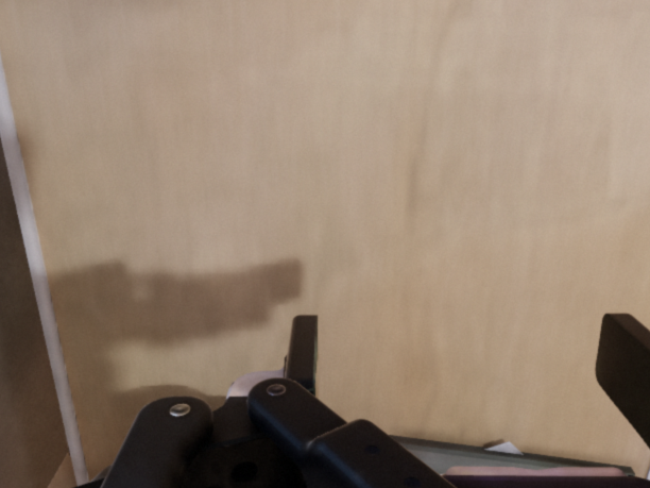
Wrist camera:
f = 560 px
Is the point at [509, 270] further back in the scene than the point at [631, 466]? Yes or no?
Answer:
no
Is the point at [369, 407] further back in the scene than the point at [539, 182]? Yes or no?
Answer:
yes
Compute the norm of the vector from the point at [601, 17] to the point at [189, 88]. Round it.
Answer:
Just about 18 cm.
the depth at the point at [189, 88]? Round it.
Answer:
Roughly 24 cm from the viewpoint.
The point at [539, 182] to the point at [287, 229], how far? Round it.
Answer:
Straight line: 12 cm.
